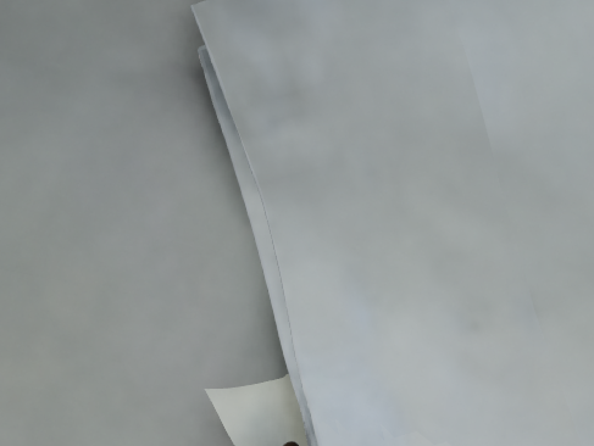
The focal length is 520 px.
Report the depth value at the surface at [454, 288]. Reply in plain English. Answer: Looks like 13.5 cm.
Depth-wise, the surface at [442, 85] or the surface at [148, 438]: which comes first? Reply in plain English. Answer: The surface at [442, 85] is closer.
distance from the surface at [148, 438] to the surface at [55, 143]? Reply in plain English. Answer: approx 8.6 cm
